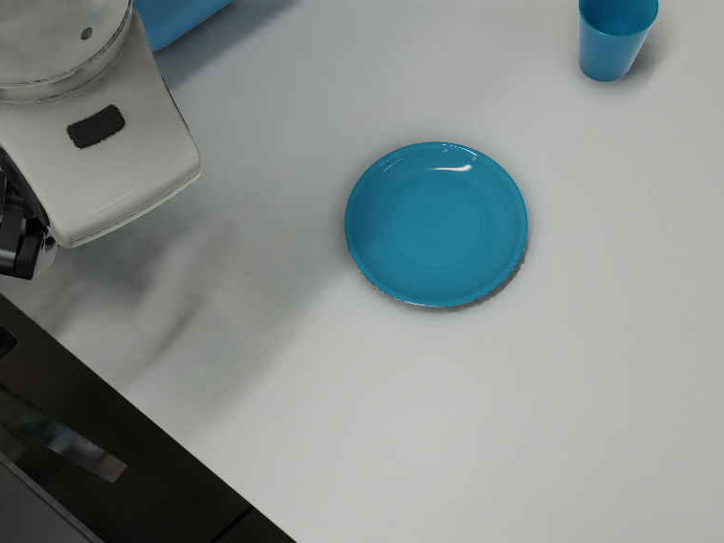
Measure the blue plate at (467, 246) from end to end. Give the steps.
True size ≈ 10.0 cm
Endpoints: (344, 224), (527, 224)
Apparent size = 527 - 344 = 183 px
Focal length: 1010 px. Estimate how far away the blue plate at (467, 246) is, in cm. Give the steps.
Distance = focal length · true size / apparent size = 1010 · 10.0 / 183 = 55.2 cm
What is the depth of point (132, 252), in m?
0.58
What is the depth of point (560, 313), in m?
0.54
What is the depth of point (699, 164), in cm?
55.6
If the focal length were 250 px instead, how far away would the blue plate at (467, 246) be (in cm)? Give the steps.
Distance = focal length · true size / apparent size = 250 · 10.0 / 183 = 13.7 cm
